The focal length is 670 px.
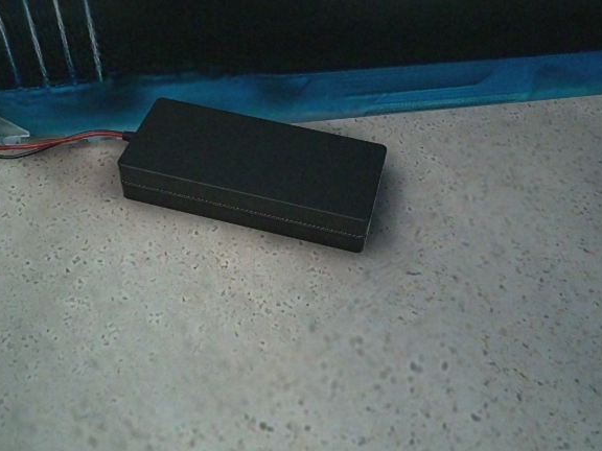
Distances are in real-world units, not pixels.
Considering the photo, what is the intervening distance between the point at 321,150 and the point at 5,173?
188 mm

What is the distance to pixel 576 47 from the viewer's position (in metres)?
0.531

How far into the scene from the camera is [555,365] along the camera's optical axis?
1.094ft

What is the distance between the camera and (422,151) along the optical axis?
16.93 inches

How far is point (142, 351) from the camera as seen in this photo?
322 millimetres

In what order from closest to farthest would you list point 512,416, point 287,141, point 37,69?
point 512,416
point 287,141
point 37,69

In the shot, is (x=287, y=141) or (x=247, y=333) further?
(x=287, y=141)

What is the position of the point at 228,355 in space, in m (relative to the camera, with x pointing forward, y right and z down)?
(0.324, -0.035, 0.063)

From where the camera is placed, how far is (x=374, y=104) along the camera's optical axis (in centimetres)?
53.4

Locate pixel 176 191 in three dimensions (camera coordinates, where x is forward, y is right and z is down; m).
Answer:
(0.368, -0.069, -0.019)

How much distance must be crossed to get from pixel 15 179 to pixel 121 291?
0.355 ft

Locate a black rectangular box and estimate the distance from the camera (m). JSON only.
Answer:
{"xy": [340, 181], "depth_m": 0.367}

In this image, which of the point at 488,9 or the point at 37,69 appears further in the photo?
the point at 488,9

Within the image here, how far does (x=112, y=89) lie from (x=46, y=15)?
2.74 inches

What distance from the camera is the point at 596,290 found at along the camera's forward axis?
36.6 centimetres

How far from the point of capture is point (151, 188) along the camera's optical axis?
14.67 inches

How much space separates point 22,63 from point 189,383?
0.265m

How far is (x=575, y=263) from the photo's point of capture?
378 millimetres
